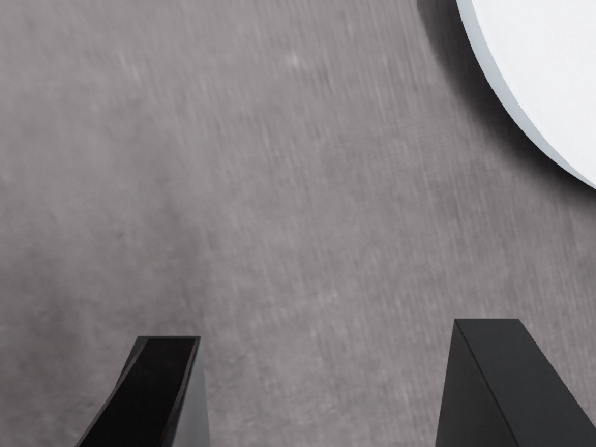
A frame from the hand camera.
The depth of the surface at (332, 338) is seven inches.
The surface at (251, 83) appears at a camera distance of seven inches.
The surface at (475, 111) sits eight inches from the camera.
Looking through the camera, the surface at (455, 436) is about three inches away.
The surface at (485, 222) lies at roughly eight inches from the camera.
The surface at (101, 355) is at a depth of six inches.
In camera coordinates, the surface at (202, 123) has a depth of seven inches.
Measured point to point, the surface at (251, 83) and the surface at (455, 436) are five inches apart.
